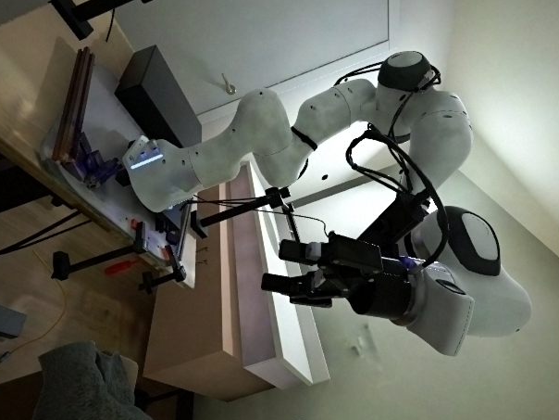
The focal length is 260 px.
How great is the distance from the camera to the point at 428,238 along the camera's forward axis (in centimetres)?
37.4

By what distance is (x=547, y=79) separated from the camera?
125.3cm

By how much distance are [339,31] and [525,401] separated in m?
2.167

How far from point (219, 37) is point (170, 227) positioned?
1.303 meters

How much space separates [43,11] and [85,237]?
115.2 cm

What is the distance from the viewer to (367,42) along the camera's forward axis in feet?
5.473

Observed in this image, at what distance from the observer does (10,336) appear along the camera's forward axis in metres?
0.893

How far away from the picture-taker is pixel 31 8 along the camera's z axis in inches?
51.40

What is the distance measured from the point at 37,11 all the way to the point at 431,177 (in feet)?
2.909

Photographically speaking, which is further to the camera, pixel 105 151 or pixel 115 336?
pixel 115 336

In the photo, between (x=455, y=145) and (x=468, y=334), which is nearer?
(x=468, y=334)

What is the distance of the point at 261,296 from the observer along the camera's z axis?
1.333 m

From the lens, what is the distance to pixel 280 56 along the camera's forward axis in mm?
1638

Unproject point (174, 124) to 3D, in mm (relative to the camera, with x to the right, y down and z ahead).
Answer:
(-348, -283, 874)

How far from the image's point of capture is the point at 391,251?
1.166 feet

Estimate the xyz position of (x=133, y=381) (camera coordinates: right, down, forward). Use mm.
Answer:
(-295, 347, 542)

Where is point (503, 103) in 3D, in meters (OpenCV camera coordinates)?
(1.340, -0.638, 1.541)

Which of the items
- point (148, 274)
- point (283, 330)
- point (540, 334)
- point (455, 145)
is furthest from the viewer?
point (540, 334)

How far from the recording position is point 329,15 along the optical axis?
153.2 centimetres

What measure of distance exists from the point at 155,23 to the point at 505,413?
2.602m

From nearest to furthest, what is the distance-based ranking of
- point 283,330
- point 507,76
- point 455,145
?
point 455,145
point 283,330
point 507,76

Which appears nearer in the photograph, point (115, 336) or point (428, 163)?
point (428, 163)

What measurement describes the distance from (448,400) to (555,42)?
175.5 centimetres
